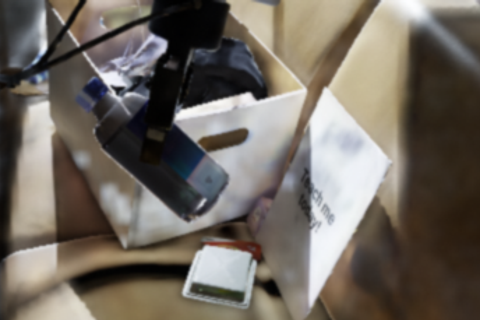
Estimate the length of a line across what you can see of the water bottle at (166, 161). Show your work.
Physical size ≈ 16.1 cm
Edge pixels: (99, 99), (214, 206)
Size in pixels = √((214 - 99)² + (206 - 99)²) = 157 px
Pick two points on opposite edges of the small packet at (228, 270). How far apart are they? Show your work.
Physical size ≈ 10.3 cm
Edge pixels: (192, 263), (253, 276)
Size in pixels = √((253 - 192)² + (276 - 263)²) = 62 px
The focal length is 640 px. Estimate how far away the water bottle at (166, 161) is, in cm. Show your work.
Distance = focal length × physical size / size in pixels = 640 × 16.1 / 157 = 65.6 cm
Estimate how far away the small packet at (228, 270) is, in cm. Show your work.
Distance = focal length × physical size / size in pixels = 640 × 10.3 / 62 = 106.3 cm
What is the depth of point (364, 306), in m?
0.900
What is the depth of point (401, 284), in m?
0.836
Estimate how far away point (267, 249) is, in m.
1.123
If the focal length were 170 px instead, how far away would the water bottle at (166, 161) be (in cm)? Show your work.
Distance = focal length × physical size / size in pixels = 170 × 16.1 / 157 = 17.4 cm
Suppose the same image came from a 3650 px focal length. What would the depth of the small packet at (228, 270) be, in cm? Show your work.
Distance = focal length × physical size / size in pixels = 3650 × 10.3 / 62 = 606.4 cm
